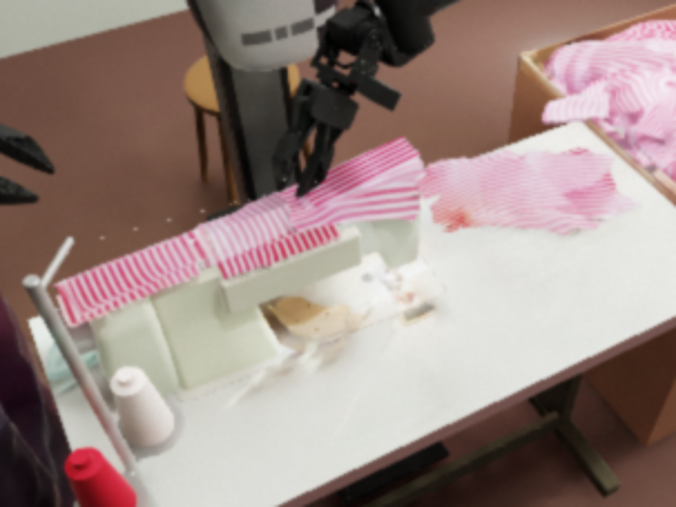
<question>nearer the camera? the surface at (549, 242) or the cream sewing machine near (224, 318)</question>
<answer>The cream sewing machine near (224, 318)</answer>
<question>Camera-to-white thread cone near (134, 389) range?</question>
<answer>About 1.04 metres</answer>
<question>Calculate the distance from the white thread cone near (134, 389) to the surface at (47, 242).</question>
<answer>About 1.84 metres</answer>
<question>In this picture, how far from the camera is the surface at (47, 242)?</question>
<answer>About 2.74 metres</answer>
